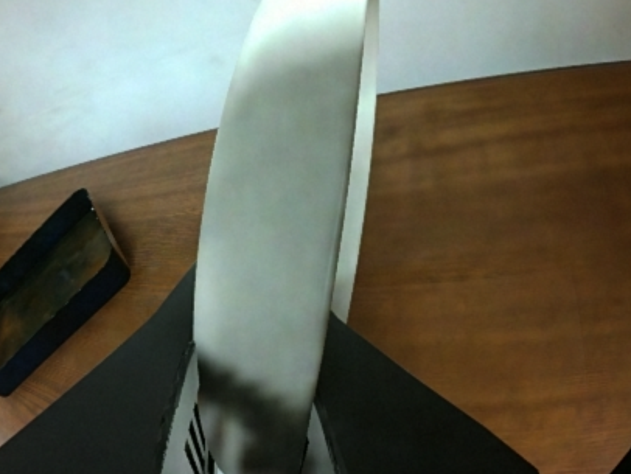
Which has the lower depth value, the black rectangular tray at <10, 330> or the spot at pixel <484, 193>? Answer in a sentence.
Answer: Comparing how far the black rectangular tray at <10, 330> and the spot at pixel <484, 193> are from the camera, the nearer is the spot at pixel <484, 193>.
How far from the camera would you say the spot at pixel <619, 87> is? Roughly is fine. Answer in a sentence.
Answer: From the lens, the spot at pixel <619, 87> is about 0.31m away.
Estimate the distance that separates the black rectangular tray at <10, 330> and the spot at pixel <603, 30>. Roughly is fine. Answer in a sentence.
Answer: The spot at pixel <603, 30> lies at a distance from the black rectangular tray at <10, 330> of about 0.80m.
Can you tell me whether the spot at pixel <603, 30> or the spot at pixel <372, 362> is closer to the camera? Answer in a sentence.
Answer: Between the spot at pixel <372, 362> and the spot at pixel <603, 30>, the nearer to the camera turns out to be the spot at pixel <372, 362>.
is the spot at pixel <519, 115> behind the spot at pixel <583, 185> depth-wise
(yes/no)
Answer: Yes
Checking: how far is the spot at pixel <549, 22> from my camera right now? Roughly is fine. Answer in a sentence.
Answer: Looking through the camera, the spot at pixel <549, 22> is about 0.32m away.
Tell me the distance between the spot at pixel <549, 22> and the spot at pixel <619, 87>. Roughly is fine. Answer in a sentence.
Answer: The estimated distance from the spot at pixel <619, 87> to the spot at pixel <549, 22> is 0.10m.
